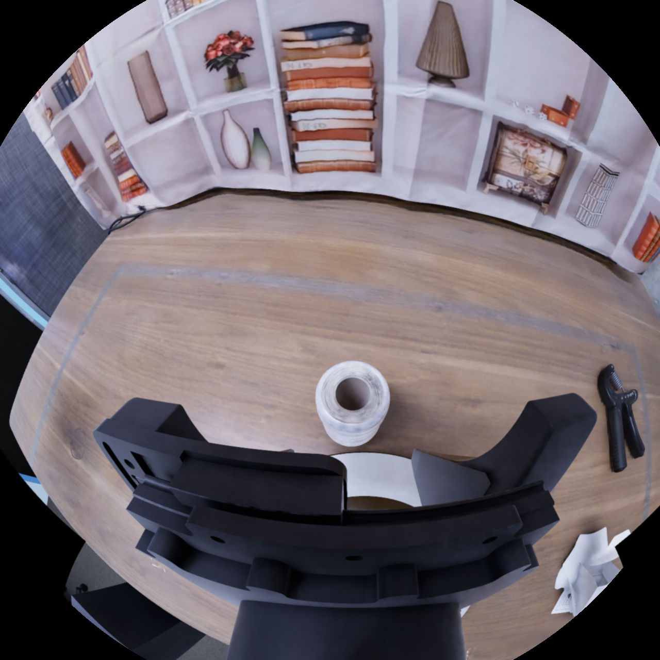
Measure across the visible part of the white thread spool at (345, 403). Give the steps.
Real span ≈ 4.6 cm
Edge pixels: (316, 403), (389, 403)
Span in the image = 389 − 316 = 73 px
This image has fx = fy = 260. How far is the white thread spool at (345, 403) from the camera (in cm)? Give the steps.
Depth = focal length × real span / span in the image = 260 × 4.6 / 73 = 16.4 cm
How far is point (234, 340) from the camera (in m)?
0.305
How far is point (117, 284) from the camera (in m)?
0.391
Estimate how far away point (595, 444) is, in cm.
18.7
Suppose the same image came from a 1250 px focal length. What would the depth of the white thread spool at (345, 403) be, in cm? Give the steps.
Depth = focal length × real span / span in the image = 1250 × 4.6 / 73 = 78.8 cm
